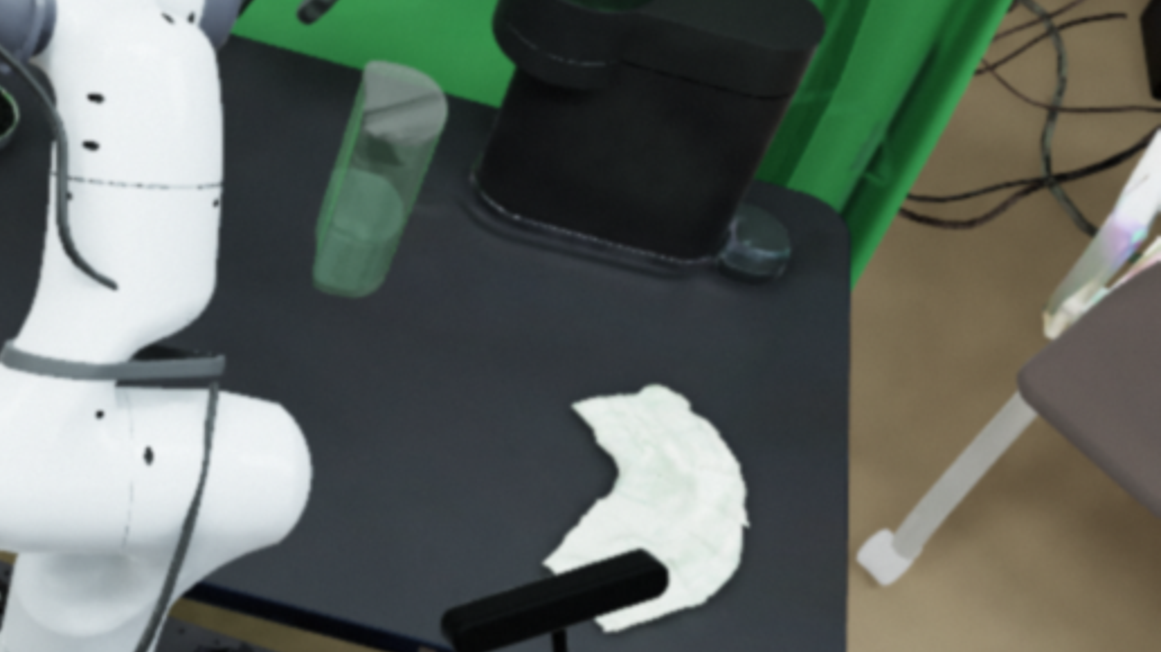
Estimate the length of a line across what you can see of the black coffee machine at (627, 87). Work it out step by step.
Physical size ≈ 27.0 cm
Opposite edges: (504, 55), (778, 128)
Apparent size = √((778 - 504)² + (128 - 55)²) = 284 px
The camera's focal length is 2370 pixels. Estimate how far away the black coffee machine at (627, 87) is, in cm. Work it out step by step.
Depth = focal length · physical size / apparent size = 2370 · 27.0 / 284 = 225.3 cm
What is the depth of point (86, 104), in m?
1.482
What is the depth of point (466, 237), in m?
2.319
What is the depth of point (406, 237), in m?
2.301
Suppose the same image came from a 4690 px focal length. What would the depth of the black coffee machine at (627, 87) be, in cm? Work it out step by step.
Depth = focal length · physical size / apparent size = 4690 · 27.0 / 284 = 445.9 cm
